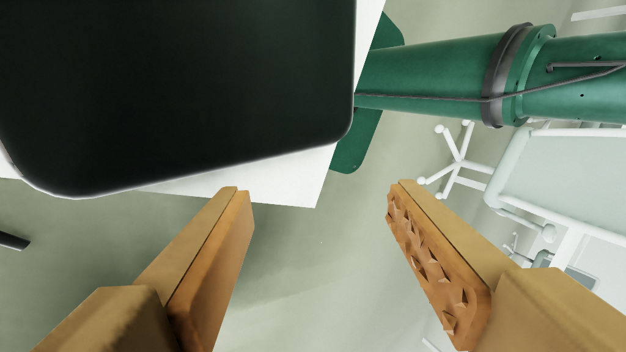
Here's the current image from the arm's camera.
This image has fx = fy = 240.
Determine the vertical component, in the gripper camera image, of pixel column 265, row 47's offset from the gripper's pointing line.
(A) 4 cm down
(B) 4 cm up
(B) 4 cm up
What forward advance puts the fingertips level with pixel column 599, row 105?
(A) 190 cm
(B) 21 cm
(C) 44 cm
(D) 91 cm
(B) 21 cm
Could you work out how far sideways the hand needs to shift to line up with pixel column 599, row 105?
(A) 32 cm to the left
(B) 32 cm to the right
(B) 32 cm to the right
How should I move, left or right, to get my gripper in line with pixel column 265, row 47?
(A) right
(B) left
(B) left
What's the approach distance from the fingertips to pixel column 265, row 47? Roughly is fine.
2 cm
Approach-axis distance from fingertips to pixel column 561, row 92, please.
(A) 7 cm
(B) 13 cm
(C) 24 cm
(C) 24 cm
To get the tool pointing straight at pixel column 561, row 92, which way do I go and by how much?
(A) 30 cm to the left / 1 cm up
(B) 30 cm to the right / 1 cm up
(B) 30 cm to the right / 1 cm up
